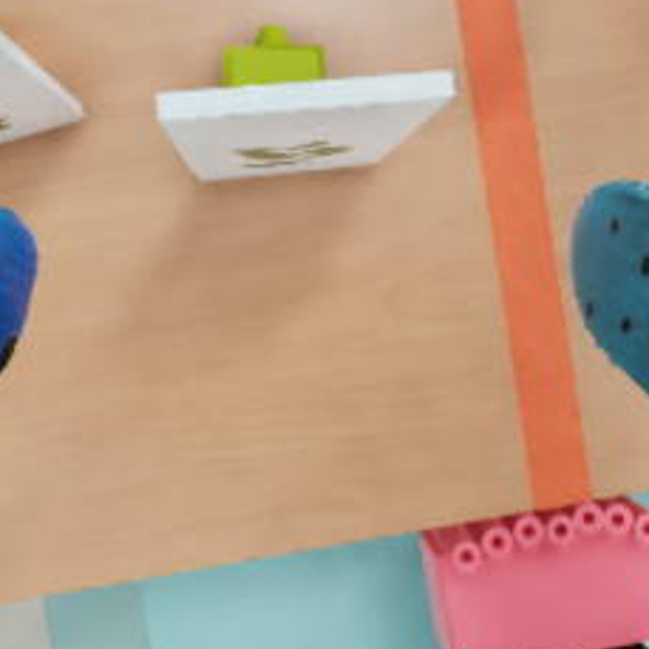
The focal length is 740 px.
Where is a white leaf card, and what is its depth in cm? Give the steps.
Pixel: (273, 89)
Edge pixels: (156, 111), (453, 82)
Apparent span = √((453 − 156)² + (111 − 82)²) = 298 px
Real span ≈ 6.0 cm
Distance = focal length × real span ÷ apparent span = 740 × 6.0 ÷ 298 = 14.9 cm
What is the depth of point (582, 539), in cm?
25.4
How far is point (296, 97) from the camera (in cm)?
14.8
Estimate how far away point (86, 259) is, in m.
0.244
